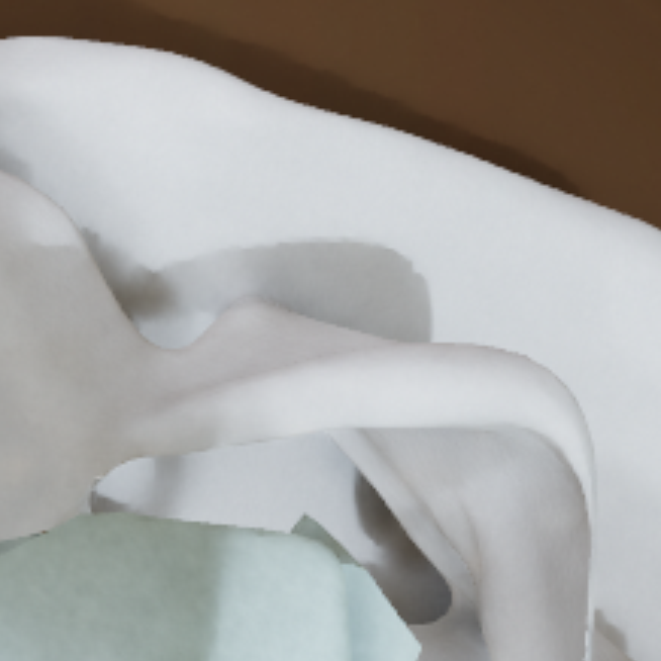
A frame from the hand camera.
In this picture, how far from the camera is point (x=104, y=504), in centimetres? 36.5 cm
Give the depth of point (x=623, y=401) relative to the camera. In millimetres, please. 405 mm
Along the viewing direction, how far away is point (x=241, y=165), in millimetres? 352 mm
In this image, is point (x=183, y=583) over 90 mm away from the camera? Yes
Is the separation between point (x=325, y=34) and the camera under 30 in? Yes
